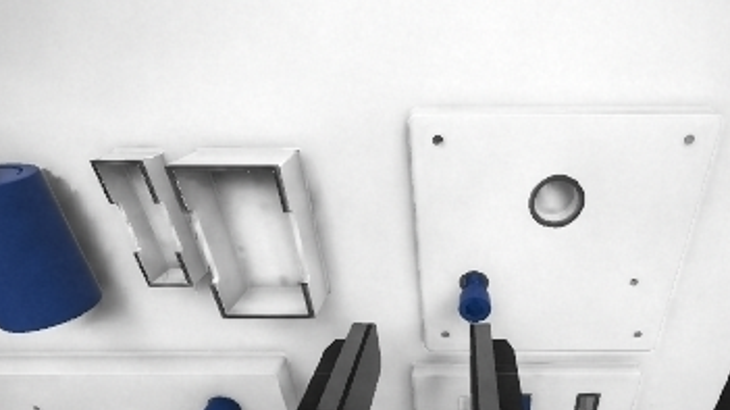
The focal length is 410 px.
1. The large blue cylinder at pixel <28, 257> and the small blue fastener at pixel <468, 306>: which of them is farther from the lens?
large blue cylinder
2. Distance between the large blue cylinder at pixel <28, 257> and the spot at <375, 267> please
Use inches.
4.9
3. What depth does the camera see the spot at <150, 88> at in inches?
7.0
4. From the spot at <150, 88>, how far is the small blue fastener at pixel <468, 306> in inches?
5.5
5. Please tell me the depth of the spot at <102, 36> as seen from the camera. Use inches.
6.8
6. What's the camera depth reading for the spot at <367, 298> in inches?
7.5
